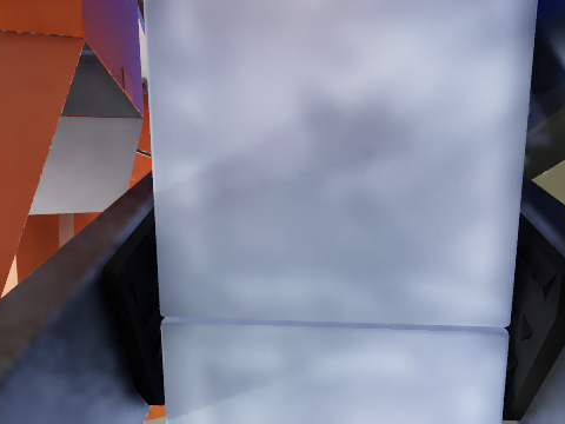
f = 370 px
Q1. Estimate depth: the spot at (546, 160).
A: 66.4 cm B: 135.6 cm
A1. A: 66.4 cm

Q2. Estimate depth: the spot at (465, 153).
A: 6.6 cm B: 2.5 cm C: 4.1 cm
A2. C: 4.1 cm

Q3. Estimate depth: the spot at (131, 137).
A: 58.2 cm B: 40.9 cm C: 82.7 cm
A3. B: 40.9 cm

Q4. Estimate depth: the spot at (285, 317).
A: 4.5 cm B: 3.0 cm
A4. A: 4.5 cm

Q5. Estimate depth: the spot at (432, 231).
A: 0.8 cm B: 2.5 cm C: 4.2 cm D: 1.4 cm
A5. C: 4.2 cm

